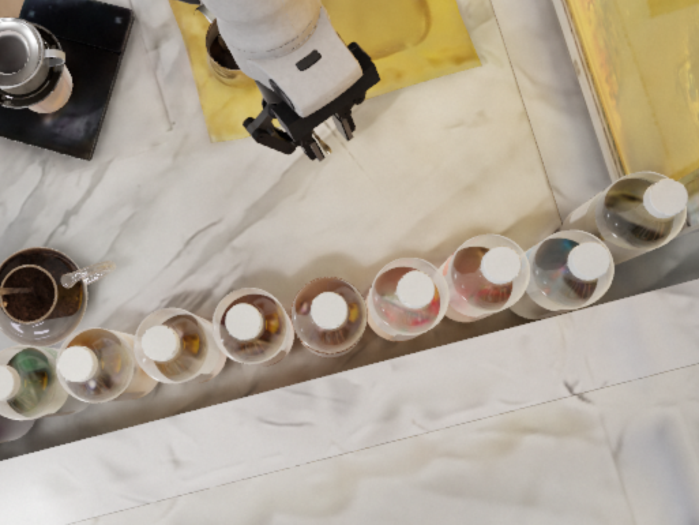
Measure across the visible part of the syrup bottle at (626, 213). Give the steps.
Physical span ~ 6.7 cm
Edge pixels: (608, 186), (650, 250)
Span in pixels = sqrt((650 - 608)**2 + (250 - 186)**2) = 77 px
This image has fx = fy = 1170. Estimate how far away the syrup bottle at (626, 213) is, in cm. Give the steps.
Distance from the camera = focal length * physical span / span in pixels = 1170 * 6.7 / 77 = 101.8 cm
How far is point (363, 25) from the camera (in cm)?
131.7
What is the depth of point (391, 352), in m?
1.260
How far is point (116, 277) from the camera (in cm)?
131.1
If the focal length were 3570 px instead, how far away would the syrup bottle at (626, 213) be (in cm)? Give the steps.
Distance from the camera = focal length * physical span / span in pixels = 3570 * 6.7 / 77 = 310.6 cm
